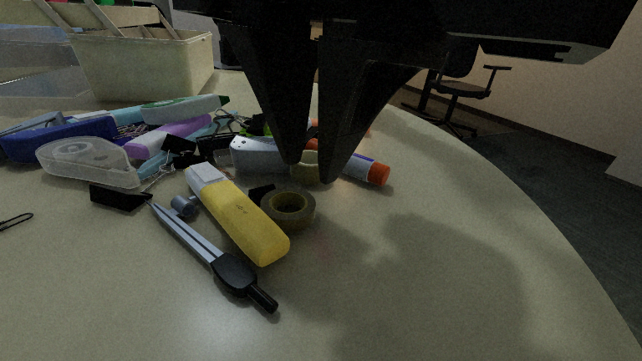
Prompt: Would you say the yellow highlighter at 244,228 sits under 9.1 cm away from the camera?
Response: No

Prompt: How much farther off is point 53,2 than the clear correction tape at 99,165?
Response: 12.3 cm

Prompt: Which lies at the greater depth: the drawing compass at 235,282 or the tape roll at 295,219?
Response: The tape roll

